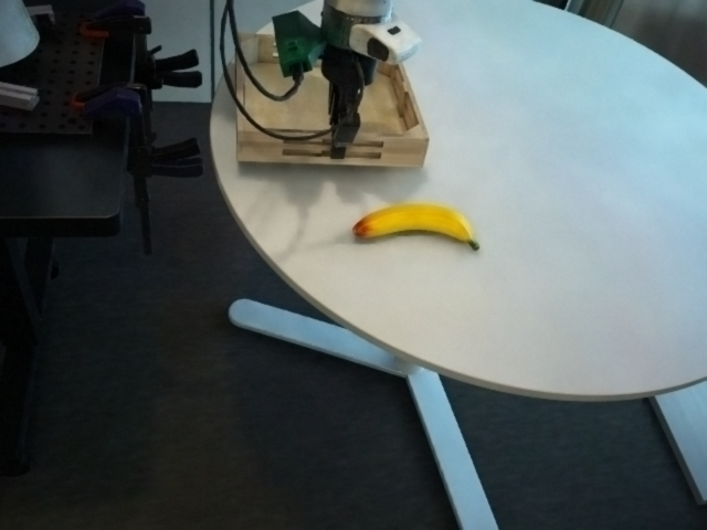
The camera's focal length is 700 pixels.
Seen from the camera, the yellow banana at pixel (x=434, y=214) lies at a depth of 100 cm.
The yellow banana at pixel (x=434, y=214) and the point at (x=169, y=392) are 91 cm apart.
The point at (x=73, y=263) has a depth from the camera of 182 cm.
From the camera, the point at (x=271, y=301) is more distant than the point at (x=685, y=210) by 69 cm.
